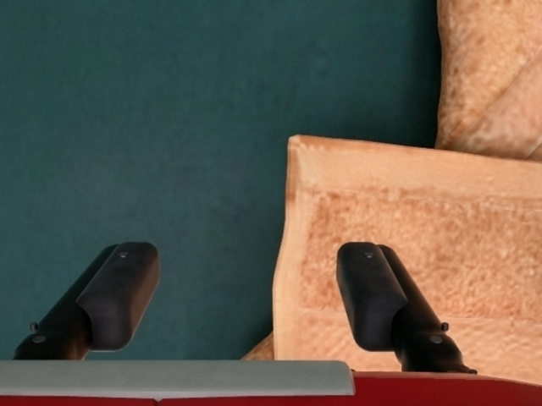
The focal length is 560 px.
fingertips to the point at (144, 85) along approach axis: 11 centimeters
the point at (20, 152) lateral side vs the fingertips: left
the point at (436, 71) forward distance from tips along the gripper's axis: 11 centimeters
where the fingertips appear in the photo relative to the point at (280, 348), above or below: above
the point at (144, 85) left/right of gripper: left
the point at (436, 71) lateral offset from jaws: right: 8 centimeters
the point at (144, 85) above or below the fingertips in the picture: above
